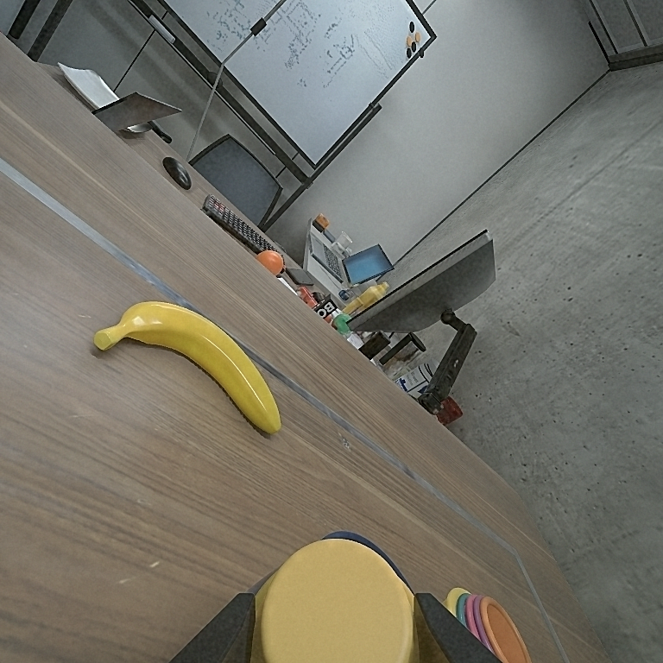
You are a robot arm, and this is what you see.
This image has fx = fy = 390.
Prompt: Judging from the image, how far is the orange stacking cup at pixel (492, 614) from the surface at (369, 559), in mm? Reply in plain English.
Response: roughly 321 millimeters

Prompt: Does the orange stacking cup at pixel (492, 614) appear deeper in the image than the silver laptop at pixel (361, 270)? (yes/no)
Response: no

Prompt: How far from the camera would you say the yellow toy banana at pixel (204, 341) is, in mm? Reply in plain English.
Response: The yellow toy banana at pixel (204, 341) sits about 336 millimeters away.

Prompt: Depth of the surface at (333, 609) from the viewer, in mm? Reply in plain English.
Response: It's roughly 88 millimeters from the lens.

